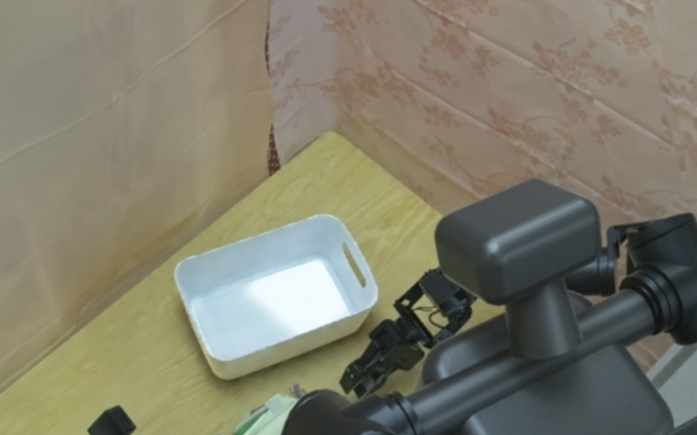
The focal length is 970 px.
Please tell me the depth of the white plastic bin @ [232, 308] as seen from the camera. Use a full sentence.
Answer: The distance between the lens and the white plastic bin @ [232, 308] is 5.5 feet.
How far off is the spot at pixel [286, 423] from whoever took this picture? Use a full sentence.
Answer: The z-distance from the camera to the spot at pixel [286, 423] is 3.3 feet.
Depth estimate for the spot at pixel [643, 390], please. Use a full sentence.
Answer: The estimated depth of the spot at pixel [643, 390] from the camera is 3.3 feet.
